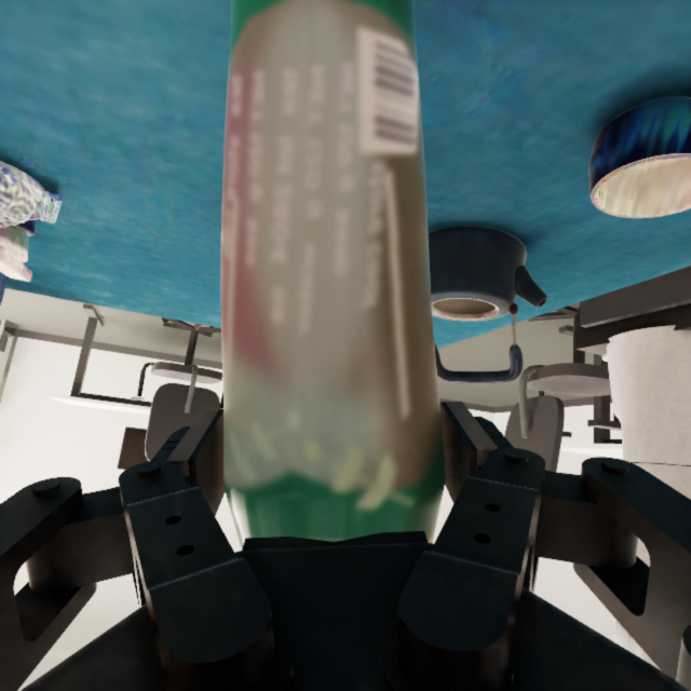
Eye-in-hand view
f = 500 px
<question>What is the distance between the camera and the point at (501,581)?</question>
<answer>That's 2.4 inches.</answer>
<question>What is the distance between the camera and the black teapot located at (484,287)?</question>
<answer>That's 15.1 inches.</answer>
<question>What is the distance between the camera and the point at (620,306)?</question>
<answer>That's 22.2 inches.</answer>
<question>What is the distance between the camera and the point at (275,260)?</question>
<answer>That's 4.9 inches.</answer>
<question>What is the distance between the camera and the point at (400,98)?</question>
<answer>That's 5.4 inches.</answer>
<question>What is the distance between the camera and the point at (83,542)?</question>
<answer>That's 3.9 inches.</answer>
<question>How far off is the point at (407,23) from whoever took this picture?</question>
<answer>Maybe 5.8 inches.</answer>
